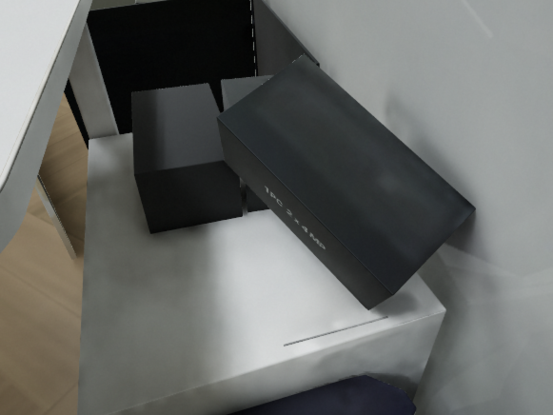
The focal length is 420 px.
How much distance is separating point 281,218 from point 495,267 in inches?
7.16

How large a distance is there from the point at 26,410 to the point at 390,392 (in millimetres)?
813

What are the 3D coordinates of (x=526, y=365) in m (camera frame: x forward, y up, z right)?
(0.297, -0.112, 0.177)

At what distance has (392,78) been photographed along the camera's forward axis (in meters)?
0.42

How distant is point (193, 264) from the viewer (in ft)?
1.37

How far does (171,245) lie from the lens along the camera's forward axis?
0.44 m

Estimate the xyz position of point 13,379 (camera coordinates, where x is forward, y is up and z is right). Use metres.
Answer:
(0.908, -0.365, -0.558)

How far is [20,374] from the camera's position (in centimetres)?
91.6

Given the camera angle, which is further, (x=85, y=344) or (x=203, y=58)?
(x=203, y=58)

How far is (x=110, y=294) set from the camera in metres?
0.39

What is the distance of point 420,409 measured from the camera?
1.583ft

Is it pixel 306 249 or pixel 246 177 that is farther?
pixel 306 249

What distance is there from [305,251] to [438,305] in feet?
0.44

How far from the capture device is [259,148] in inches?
13.38

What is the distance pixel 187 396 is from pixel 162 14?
797 millimetres

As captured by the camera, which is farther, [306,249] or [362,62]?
[362,62]

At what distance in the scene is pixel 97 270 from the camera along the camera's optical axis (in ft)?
1.35
